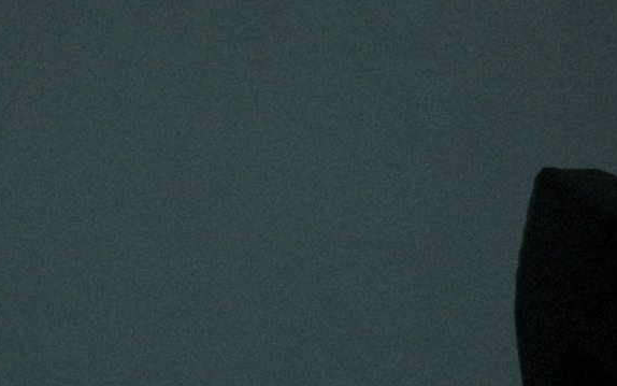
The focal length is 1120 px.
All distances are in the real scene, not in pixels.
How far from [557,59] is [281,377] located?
0.160 m

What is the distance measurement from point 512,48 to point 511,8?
0.015m

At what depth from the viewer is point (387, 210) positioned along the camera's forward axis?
41.2 cm

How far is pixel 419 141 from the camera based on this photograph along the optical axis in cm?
40.0

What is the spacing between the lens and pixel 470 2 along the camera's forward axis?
0.377 meters

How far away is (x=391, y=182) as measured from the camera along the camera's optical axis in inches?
16.00

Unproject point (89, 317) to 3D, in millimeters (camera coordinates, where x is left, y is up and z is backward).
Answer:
(80, -46, -407)

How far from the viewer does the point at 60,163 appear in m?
0.373

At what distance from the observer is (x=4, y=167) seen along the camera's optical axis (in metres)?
0.368

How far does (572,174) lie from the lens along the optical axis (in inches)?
3.22

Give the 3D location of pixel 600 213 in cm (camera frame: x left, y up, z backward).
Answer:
(-1.8, -0.1, -7.0)

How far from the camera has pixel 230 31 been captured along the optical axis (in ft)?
1.189

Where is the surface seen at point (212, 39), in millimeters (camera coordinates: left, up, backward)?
(31, 50, -362)

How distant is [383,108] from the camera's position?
15.35 inches
